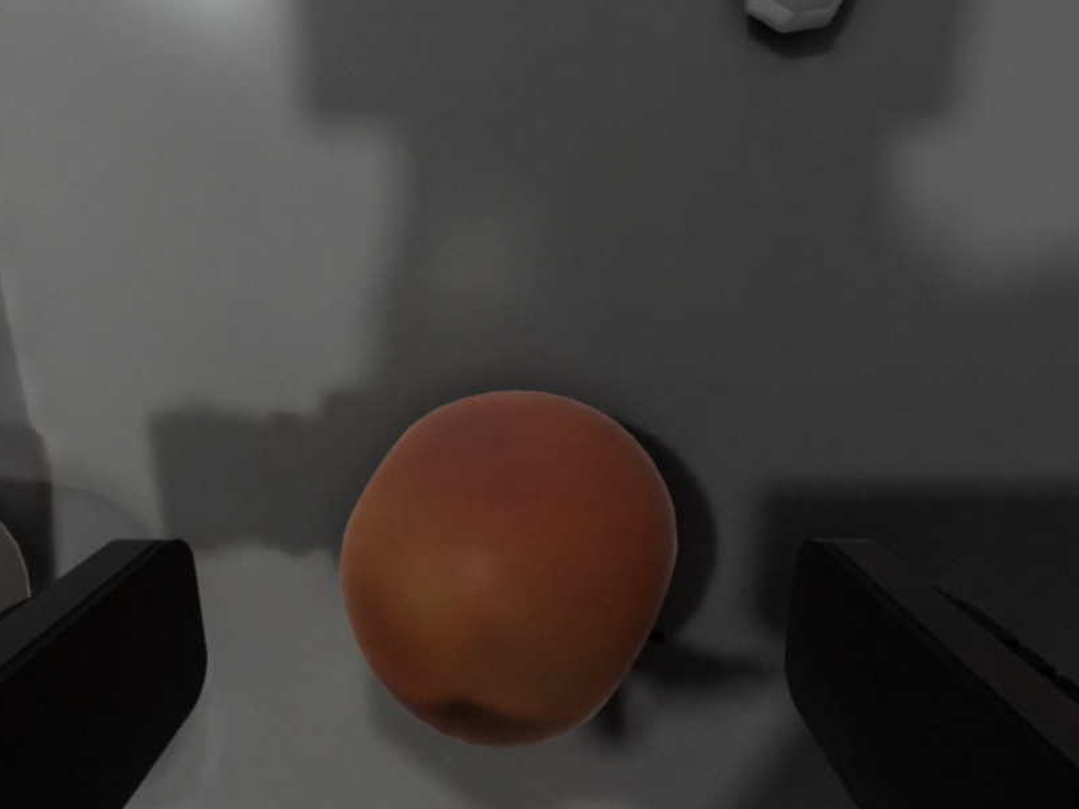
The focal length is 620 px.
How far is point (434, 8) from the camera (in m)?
0.092
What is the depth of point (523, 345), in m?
0.105
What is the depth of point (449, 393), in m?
0.107
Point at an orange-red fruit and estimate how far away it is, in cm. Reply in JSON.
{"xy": [476, 579], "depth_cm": 6.5}
